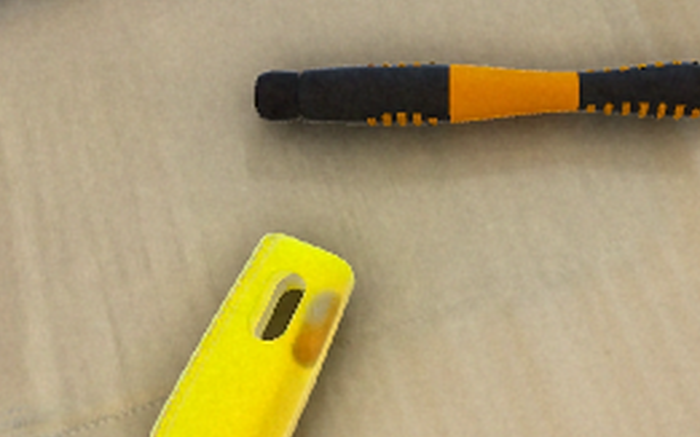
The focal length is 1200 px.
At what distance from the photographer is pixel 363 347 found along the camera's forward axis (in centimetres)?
26.5

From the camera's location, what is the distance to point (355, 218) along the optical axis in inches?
10.81

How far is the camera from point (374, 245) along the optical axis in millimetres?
272

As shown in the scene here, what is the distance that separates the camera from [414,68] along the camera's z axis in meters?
0.270

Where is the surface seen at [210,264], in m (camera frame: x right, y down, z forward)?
(-0.031, 0.010, 0.275)

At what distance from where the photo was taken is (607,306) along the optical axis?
26.2cm

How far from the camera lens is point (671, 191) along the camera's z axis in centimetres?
26.9

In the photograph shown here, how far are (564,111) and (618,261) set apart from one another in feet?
0.119

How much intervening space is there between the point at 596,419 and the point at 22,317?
0.424 feet

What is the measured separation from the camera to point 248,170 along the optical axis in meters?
0.281

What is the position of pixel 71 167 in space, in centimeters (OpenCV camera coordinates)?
(-6.6, -1.2, 28.6)

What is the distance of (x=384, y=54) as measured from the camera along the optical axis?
28.6 cm

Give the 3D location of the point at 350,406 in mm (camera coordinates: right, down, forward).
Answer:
(0, 40, 261)

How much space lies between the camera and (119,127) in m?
0.288
